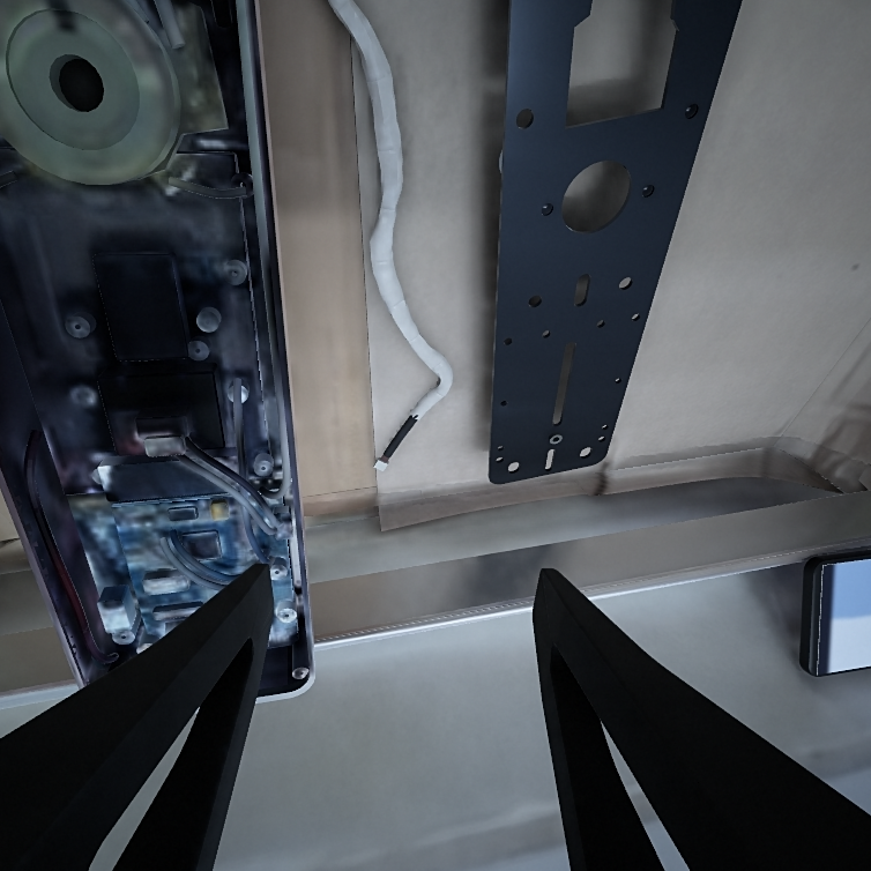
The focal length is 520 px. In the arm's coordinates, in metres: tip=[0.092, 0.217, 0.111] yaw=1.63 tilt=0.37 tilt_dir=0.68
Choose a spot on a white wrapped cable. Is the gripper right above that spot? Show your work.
White wrapped cable: pixel (374, 54)
Where the gripper would land: (335, 244)
Gap right in the picture ≈ 0.018 m
Gap up in the picture ≈ 0.067 m
Picture right, in the arm's axes = (cos(yaw), sin(yaw)) = (cos(1.63), sin(1.63)) = (-0.059, 0.998)
Picture up, in the arm's axes = (-sin(yaw), cos(yaw)) = (-0.998, -0.059)
Move = gap right * picture right + gap up * picture up = 0.018 * (-0.059, 0.998) + 0.067 * (-0.998, -0.059) = (-0.068, 0.014) m
New position = tip + move = (0.092, 0.217) + (-0.068, 0.014) = (0.024, 0.231) m
Length of the move = sqrt((-0.068)^2 + 0.014^2) = 0.069 m
Lined up (within 0.02 m)? 0.069 >= 0.02, so no
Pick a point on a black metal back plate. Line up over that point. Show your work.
Black metal back plate: pixel (639, 248)
Where the gripper would land: (335, 244)
Gap right in the picture ≈ 0.122 m
Gap up in the picture ≈ 0.005 m
Picture right, in the arm's axes = (cos(yaw), sin(yaw)) = (cos(1.63), sin(1.63)) = (-0.059, 0.998)
Picture up, in the arm's axes = (-sin(yaw), cos(yaw)) = (-0.998, -0.059)
Move = gap right * picture right + gap up * picture up = 0.122 * (-0.059, 0.998) + 0.005 * (-0.998, -0.059) = (-0.012, 0.121) m
New position = tip + move = (0.092, 0.217) + (-0.012, 0.121) = (0.080, 0.338) m
Length of the move = sqrt((-0.012)^2 + 0.121^2) = 0.122 m
Lined up before moving (within 0.02 m)? 0.122 >= 0.02, so no
